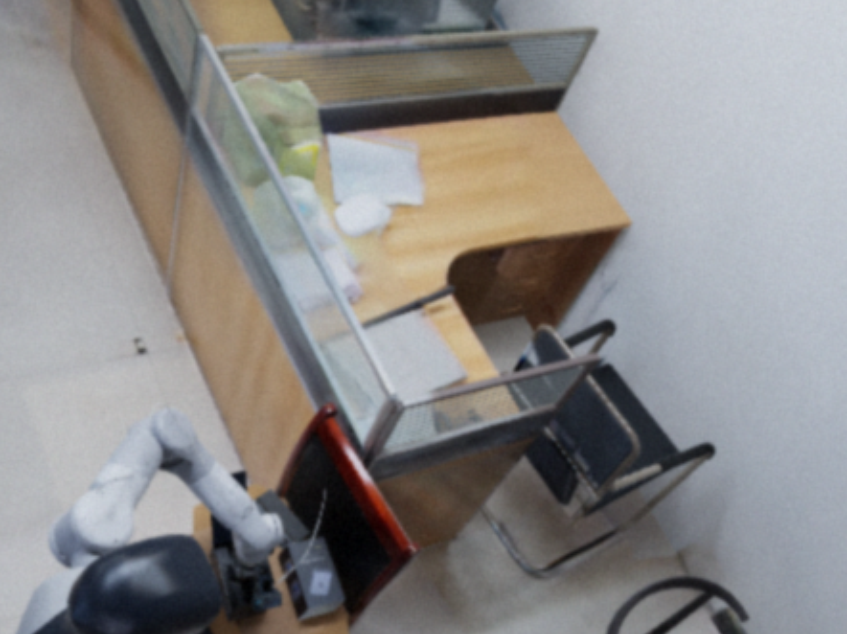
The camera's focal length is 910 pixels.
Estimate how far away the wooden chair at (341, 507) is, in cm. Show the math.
Actual size ≈ 45.0 cm
Opposite edges: (302, 431), (385, 593)
Size in the image = √((385 − 302)² + (593 − 431)²) = 182 px
Distance from the camera = focal length × actual size / size in the image = 910 × 45.0 / 182 = 225.0 cm
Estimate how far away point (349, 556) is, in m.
2.266
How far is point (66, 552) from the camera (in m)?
1.608
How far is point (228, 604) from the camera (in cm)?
216.6
